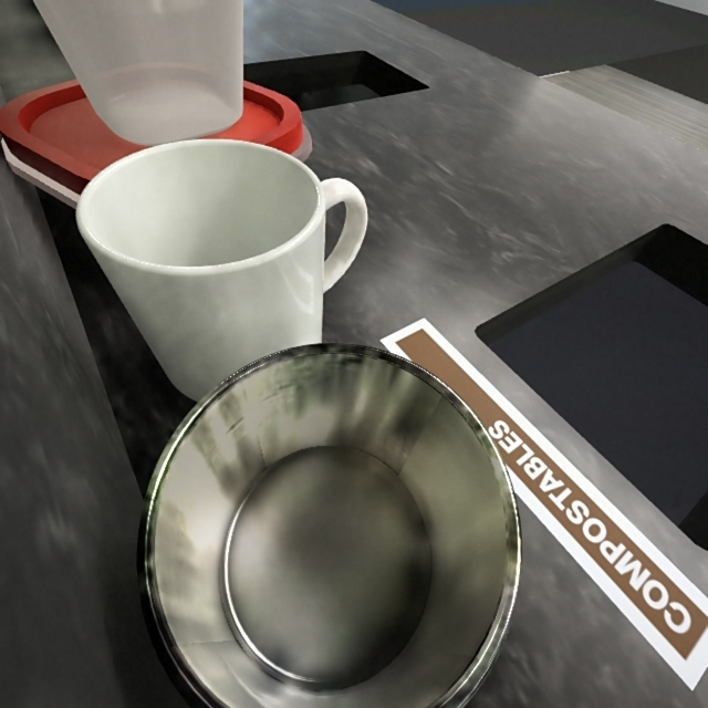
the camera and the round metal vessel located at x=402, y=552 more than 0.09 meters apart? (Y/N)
Y

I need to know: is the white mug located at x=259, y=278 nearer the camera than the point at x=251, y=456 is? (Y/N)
Y

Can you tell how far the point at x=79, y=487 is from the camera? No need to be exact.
0.10 meters

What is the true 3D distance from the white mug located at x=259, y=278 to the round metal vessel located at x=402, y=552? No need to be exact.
0.12 meters

